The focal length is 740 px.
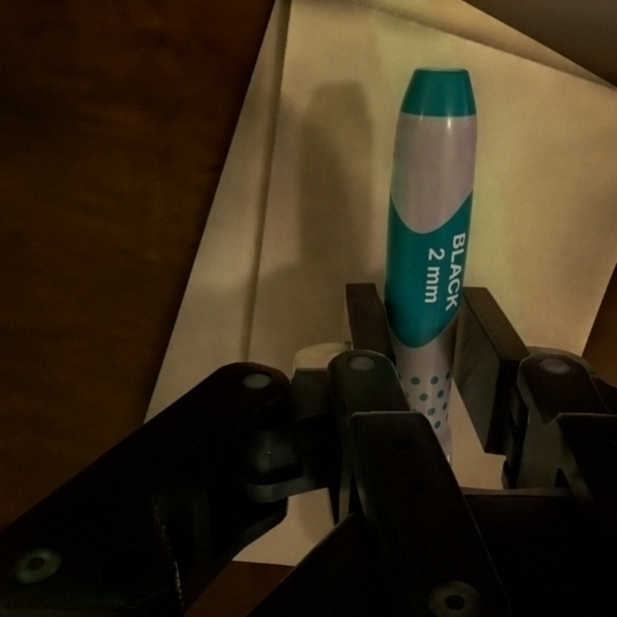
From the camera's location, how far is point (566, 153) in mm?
188

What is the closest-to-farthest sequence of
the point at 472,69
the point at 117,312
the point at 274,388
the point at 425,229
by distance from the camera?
the point at 274,388 → the point at 425,229 → the point at 472,69 → the point at 117,312

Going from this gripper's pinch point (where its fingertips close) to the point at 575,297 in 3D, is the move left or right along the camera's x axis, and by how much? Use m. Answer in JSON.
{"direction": "right", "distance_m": 0.049}

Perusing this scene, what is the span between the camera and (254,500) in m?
0.126

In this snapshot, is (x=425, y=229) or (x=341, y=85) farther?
(x=341, y=85)

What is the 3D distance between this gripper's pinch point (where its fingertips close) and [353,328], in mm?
30

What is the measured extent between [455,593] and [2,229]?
0.169 metres

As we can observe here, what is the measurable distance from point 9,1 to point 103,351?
96mm

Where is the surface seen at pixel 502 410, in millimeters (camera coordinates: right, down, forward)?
(37, 20, 142)

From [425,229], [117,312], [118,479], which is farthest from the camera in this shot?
[117,312]

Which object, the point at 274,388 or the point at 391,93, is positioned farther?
the point at 391,93

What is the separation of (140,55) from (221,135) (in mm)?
28

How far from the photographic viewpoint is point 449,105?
0.140 m

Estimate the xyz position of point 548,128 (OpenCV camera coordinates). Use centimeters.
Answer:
(6.0, -4.5, 18.6)

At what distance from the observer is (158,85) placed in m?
0.191

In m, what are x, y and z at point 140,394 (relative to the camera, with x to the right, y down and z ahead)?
(-0.051, 0.026, 0.223)

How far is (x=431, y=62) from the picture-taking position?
0.595 feet

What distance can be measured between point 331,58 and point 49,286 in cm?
10.1

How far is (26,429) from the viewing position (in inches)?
8.92

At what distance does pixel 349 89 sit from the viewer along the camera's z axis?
18.3 cm

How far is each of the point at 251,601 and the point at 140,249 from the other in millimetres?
130

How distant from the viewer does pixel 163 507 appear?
0.326ft

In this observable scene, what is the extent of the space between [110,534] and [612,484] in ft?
0.205

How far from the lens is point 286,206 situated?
195 millimetres

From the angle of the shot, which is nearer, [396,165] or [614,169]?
[396,165]

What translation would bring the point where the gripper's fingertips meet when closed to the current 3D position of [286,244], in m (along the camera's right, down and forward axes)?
(-0.031, -0.021, 0.024)

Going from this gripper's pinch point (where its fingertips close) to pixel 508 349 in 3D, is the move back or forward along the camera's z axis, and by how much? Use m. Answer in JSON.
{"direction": "back", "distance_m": 0.033}
